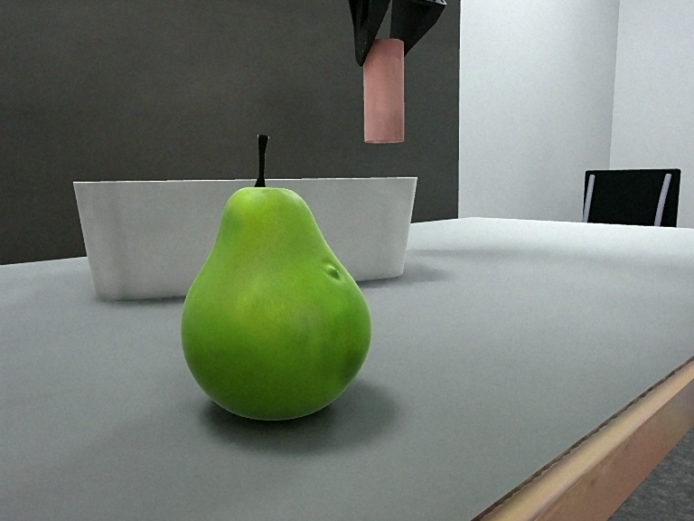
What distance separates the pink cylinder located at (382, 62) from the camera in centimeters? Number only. 55.7
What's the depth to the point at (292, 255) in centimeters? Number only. 18.4
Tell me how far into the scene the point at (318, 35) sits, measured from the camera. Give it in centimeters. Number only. 87.4
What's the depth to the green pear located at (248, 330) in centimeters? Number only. 17.0
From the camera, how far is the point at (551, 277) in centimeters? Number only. 46.0
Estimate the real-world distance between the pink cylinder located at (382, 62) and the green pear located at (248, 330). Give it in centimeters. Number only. 45.5
